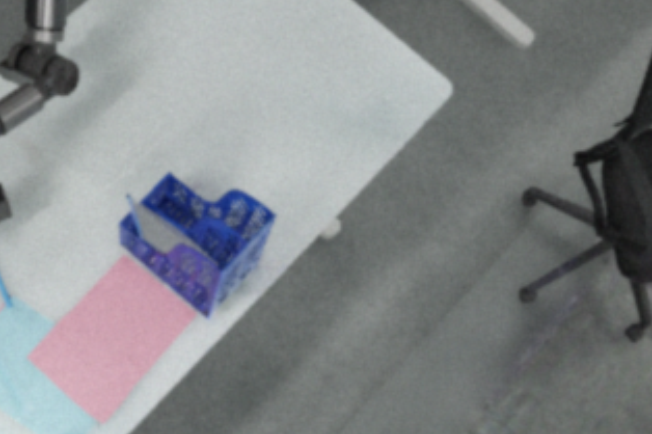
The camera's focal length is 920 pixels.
Q: What would you say the width of the pink sheet at 106,335 is? Reply in plain English.
A: Edge to edge, the pink sheet at 106,335 spans about 0.7 ft.
Q: Roughly how long would you say the pink sheet at 106,335 is? Reply in plain English.
A: The real-world length of the pink sheet at 106,335 comes to approximately 1.0 ft.
